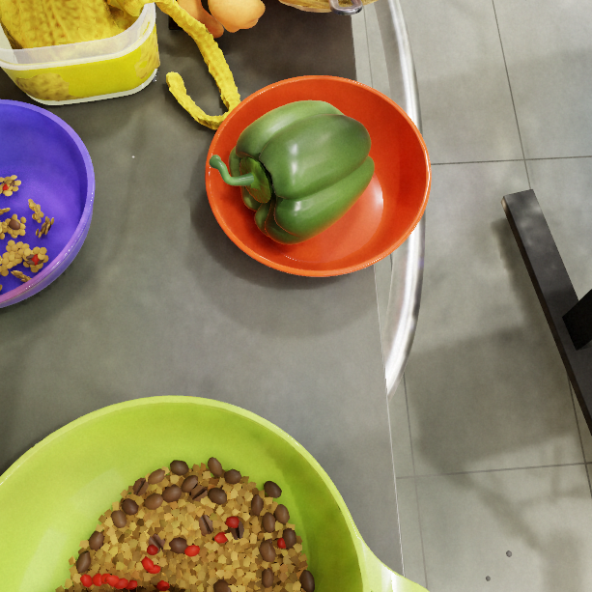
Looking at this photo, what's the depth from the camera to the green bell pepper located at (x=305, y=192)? Approx. 41 centimeters.
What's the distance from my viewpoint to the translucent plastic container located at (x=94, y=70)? Approx. 47 centimeters.
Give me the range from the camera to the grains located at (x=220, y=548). Approx. 40 centimeters.
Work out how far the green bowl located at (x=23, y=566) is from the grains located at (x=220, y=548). Approx. 10 centimeters.
